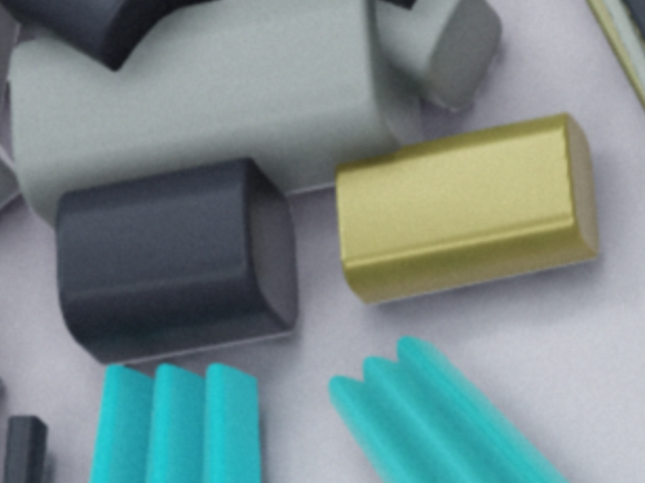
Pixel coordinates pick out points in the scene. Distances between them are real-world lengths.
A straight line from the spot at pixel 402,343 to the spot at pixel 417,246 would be 0.9 cm long.
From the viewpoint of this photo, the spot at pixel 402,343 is 53.9 cm away.
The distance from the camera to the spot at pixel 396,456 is 53.5 cm.
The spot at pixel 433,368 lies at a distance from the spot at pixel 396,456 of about 0.9 cm.
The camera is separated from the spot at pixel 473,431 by 53.5 cm.
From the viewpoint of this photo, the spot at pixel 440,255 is 54.1 cm away.
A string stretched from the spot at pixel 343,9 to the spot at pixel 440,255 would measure 2.4 cm.
